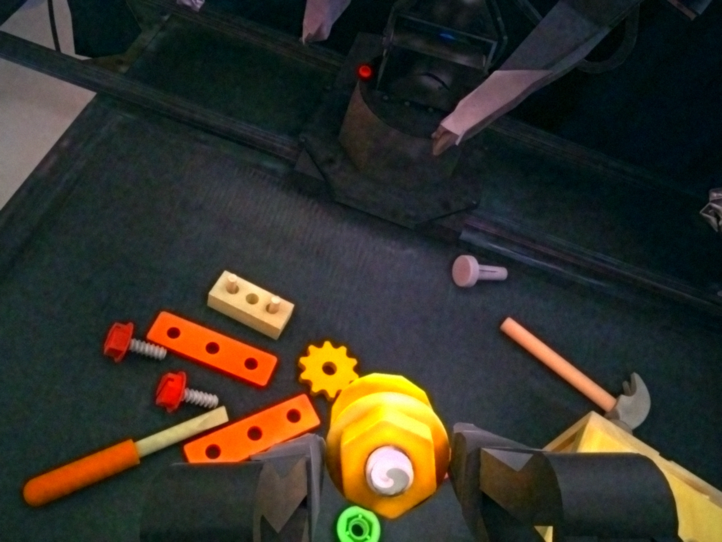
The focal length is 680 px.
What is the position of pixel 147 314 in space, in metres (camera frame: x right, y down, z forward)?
(-0.187, 0.038, 0.593)

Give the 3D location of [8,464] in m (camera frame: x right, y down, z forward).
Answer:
(-0.259, 0.142, 0.497)

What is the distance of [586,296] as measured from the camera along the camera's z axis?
0.735 metres

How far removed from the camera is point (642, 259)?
0.789 metres

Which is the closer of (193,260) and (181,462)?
(181,462)

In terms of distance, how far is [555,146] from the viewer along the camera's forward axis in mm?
843

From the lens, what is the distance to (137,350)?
0.556 meters

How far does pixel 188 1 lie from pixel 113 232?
1.104 ft

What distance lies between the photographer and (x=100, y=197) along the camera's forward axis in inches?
25.57

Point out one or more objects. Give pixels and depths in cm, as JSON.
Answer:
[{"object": "yellow nut", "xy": [365, 435], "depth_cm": 17.4}, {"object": "toy fastener", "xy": [462, 272], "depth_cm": 68.4}, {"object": "orange strip", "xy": [235, 434], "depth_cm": 54.6}, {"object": "yellow gear", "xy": [317, 378], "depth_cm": 58.8}]

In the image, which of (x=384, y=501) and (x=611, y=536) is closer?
(x=611, y=536)

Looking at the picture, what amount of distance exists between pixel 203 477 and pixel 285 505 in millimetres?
27

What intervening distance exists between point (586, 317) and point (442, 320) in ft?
0.544

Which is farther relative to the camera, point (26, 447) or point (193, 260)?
point (193, 260)

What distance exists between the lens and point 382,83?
2.149 feet

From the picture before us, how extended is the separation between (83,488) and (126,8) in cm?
64.7

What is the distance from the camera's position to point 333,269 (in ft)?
2.198

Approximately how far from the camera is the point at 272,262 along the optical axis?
2.153 feet
